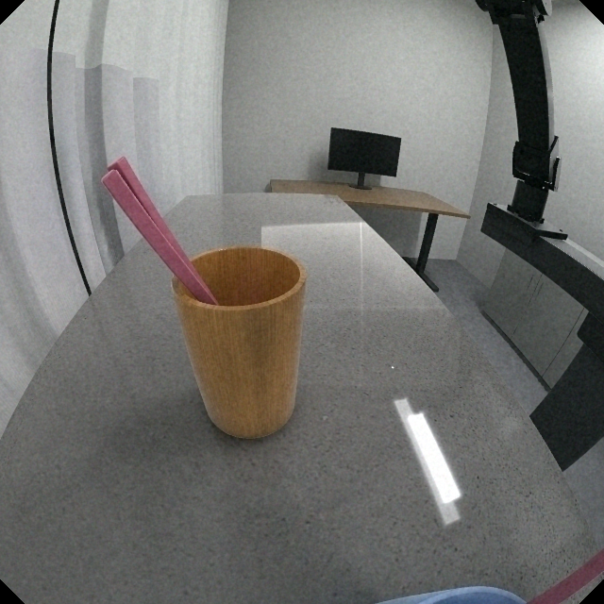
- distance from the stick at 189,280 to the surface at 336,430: 7 inches
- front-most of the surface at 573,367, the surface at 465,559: The surface at 465,559
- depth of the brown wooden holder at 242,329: 6 inches
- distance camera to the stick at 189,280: 6 inches
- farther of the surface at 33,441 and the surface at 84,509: The surface at 33,441
